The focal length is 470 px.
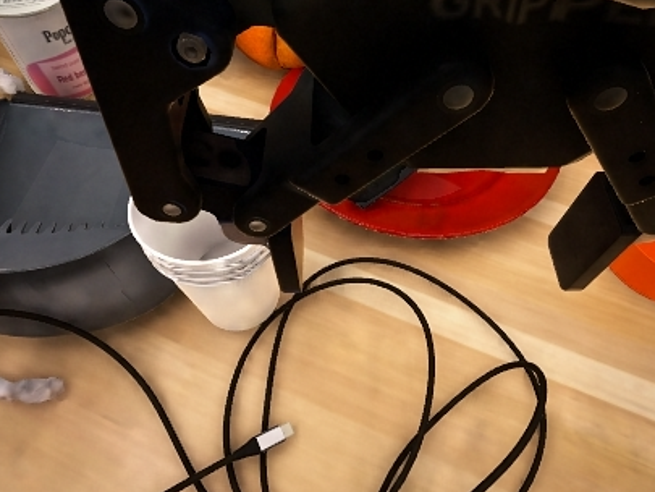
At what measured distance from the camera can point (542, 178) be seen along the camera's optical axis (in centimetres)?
37.2

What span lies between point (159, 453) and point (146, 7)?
283 mm

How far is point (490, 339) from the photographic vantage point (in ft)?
1.062

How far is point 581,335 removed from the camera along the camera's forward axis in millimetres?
324

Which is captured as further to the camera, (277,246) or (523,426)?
(523,426)

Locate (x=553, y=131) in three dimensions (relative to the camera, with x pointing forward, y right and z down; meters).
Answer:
(0.088, 0.044, -0.022)

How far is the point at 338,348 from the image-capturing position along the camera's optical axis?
1.057 feet

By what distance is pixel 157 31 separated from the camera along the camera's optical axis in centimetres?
6.9

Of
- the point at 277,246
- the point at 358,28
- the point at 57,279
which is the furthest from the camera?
the point at 57,279

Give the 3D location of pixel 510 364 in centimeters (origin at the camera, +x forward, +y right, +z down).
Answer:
(28.0, 11.3, 7.3)

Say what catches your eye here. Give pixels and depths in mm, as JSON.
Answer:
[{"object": "black cable", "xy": [272, 441], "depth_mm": 281}]

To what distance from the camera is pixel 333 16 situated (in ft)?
0.229

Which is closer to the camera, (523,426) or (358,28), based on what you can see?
(358,28)

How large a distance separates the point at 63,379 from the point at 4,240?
98 mm

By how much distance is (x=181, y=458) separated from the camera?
0.283 meters

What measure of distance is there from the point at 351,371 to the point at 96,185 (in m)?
0.244

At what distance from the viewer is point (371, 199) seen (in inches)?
14.06

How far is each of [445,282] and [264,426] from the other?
0.163 meters
